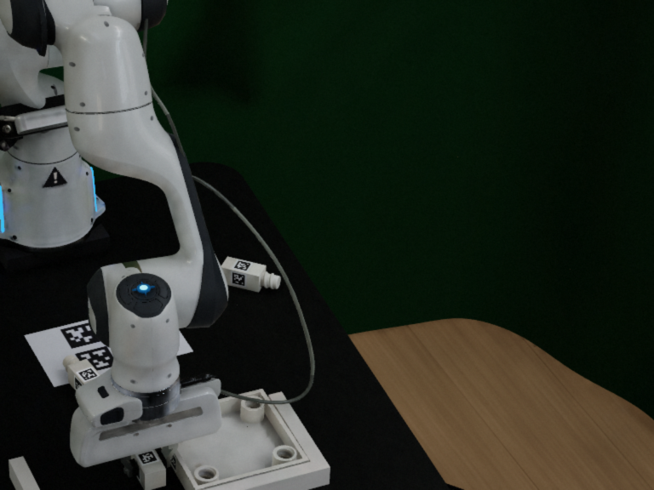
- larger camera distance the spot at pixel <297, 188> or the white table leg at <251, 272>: the spot at pixel <297, 188>
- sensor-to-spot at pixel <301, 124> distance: 13.6 feet
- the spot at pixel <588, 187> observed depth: 13.8 feet
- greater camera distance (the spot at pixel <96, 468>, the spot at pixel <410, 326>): the spot at pixel <410, 326>
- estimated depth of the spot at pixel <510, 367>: 14.6 feet
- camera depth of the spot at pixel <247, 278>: 11.0 feet
